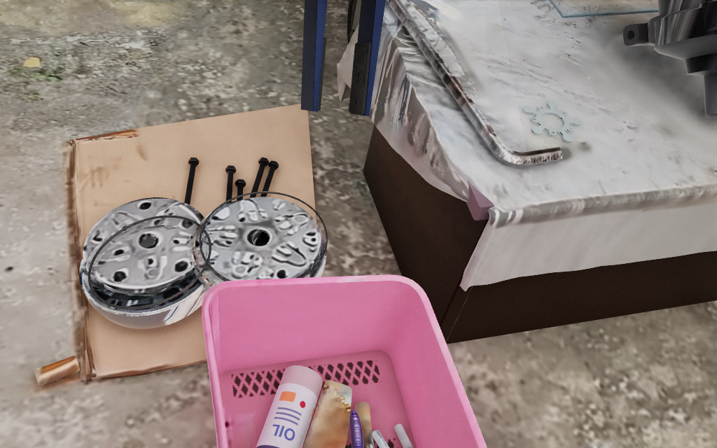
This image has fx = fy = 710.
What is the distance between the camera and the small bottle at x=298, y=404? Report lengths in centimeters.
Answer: Around 65.3 cm.
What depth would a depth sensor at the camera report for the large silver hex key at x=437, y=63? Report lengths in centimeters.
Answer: Around 66.6 cm.
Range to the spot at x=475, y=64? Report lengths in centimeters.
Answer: Around 69.4 cm.
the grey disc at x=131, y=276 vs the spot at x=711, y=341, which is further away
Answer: The spot at x=711, y=341.
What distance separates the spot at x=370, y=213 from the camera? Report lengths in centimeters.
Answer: Around 87.6 cm.
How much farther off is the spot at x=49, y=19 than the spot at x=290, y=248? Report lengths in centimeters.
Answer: Around 30.0 cm.
